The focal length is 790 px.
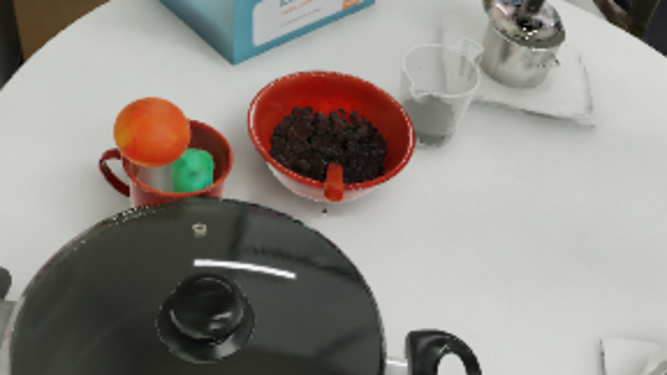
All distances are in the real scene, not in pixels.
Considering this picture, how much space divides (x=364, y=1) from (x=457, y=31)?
0.122 meters

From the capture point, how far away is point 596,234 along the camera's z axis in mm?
804

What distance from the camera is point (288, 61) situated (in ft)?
3.008

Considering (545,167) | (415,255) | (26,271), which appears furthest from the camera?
(545,167)

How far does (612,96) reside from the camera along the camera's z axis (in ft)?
3.172

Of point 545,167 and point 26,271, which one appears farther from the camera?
point 545,167

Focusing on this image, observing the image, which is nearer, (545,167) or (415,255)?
(415,255)

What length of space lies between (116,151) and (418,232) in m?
0.286

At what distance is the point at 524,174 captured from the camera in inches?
33.43

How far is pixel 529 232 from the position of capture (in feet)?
2.603

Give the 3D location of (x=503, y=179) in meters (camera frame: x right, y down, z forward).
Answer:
(0.184, -0.009, 0.840)

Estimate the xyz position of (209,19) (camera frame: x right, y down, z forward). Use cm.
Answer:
(-13.1, -18.2, 88.5)

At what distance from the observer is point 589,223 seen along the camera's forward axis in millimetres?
814

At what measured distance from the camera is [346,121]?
83.5cm

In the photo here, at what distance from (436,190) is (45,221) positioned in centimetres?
36.8

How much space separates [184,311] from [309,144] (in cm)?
33.0

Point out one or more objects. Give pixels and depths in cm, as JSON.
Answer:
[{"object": "clear measuring cup", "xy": [441, 68], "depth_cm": 85.6}, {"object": "red bowl", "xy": [374, 107], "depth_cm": 82.5}, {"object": "orange ball", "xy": [140, 133], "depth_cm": 65.0}]

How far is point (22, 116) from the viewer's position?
31.57 inches
